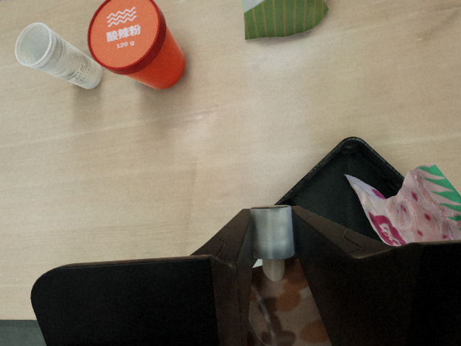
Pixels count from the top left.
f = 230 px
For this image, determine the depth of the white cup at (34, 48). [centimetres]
38.1cm
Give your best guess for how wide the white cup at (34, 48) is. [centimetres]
6.2cm
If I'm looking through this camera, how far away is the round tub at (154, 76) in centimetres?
35.8cm
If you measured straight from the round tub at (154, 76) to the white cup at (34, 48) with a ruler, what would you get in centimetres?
22.1cm
